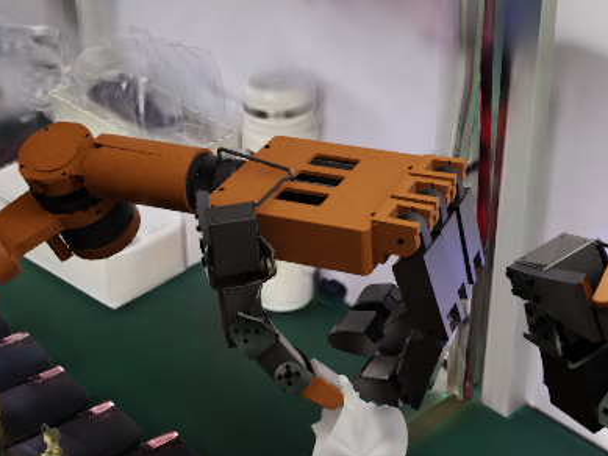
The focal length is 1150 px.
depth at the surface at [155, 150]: 85.8 cm
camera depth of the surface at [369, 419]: 83.3 cm
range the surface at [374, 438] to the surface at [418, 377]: 7.3 cm
